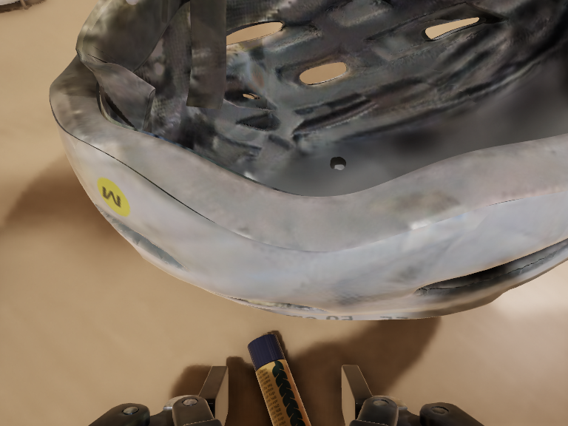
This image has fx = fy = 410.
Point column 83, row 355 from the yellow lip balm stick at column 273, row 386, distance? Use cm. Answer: 9.9
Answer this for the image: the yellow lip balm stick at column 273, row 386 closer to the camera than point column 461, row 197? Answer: no
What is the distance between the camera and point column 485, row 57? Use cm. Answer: 22.9
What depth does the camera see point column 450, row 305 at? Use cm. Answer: 14.4
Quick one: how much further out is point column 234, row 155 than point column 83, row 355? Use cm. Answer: 3.3
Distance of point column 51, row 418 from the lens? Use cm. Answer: 19.2
